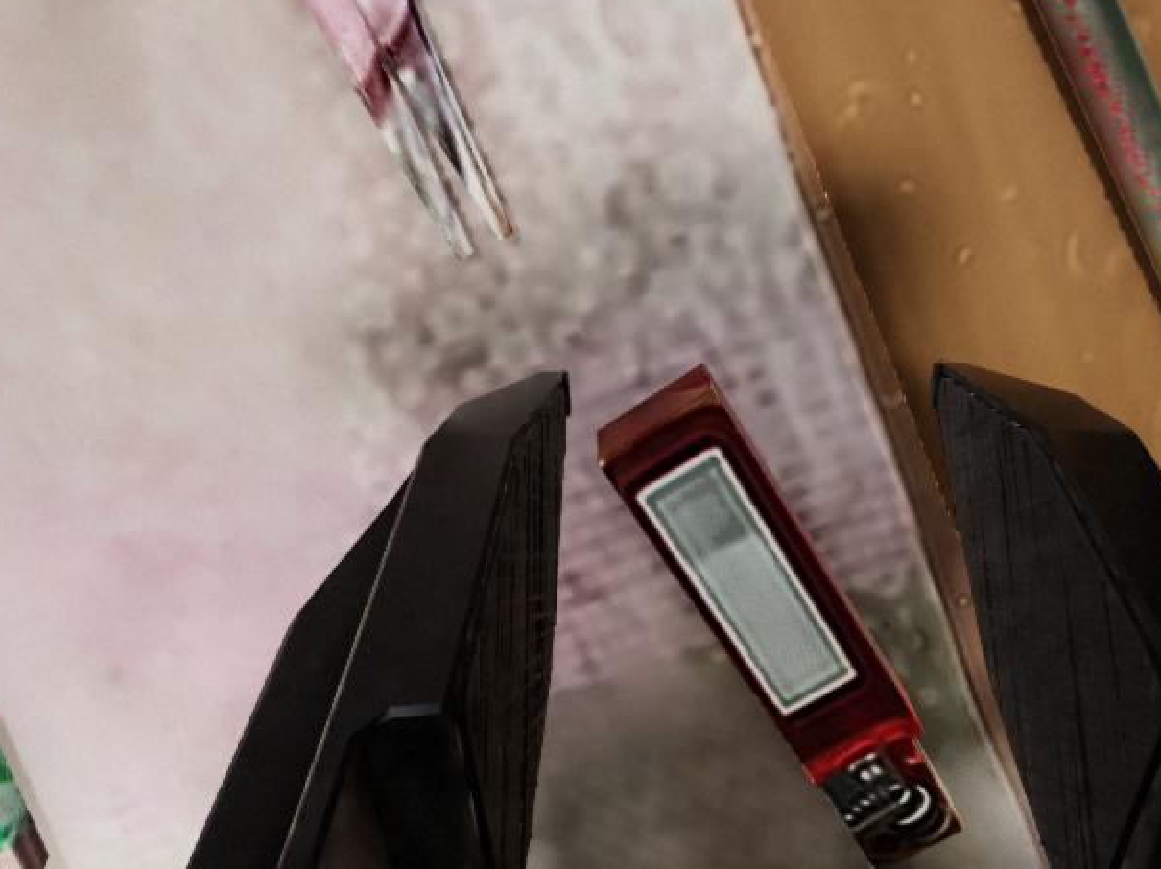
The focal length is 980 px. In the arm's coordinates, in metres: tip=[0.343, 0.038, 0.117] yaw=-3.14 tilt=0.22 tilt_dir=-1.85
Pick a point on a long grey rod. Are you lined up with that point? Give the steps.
Long grey rod: at (1121, 123)
Spot straight below the gripper: (730, 271)
Gap right in the picture ≈ 0.048 m
Gap up in the picture ≈ 0.021 m
Picture right, in the arm's axes = (cos(yaw), sin(yaw)) = (cos(-3.14), sin(-3.14)) = (-1.000, -0.002)
Picture up, in the arm's axes = (-sin(yaw), cos(yaw)) = (0.002, -1.000)
Move = gap right * picture right + gap up * picture up = 0.048 * (-1.000, -0.002) + 0.021 * (0.002, -1.000) = (-0.048, -0.021) m
New position = tip + move = (0.343, 0.038) + (-0.048, -0.021) = (0.295, 0.017) m
Distance to move = sqrt((-0.048)^2 + (-0.021)^2) = 0.052 m
Lined up (within 0.02 m)? 0.052 >= 0.02, so no
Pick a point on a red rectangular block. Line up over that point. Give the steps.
Red rectangular block: at (803, 630)
Spot straight below the gripper: (730, 271)
Gap right in the picture ≈ 0.010 m
Gap up in the picture ≈ -0.051 m
Picture right, in the arm's axes = (cos(yaw), sin(yaw)) = (cos(-3.14), sin(-3.14)) = (-1.000, -0.002)
Picture up, in the arm's axes = (-sin(yaw), cos(yaw)) = (0.002, -1.000)
Move = gap right * picture right + gap up * picture up = 0.010 * (-1.000, -0.002) + (-0.051) * (0.002, -1.000) = (-0.010, 0.051) m
New position = tip + move = (0.343, 0.038) + (-0.010, 0.051) = (0.333, 0.089) m
Distance to move = sqrt((-0.010)^2 + 0.051^2) = 0.052 m
Lined up to begin with (within 0.02 m)? 0.052 >= 0.02, so no
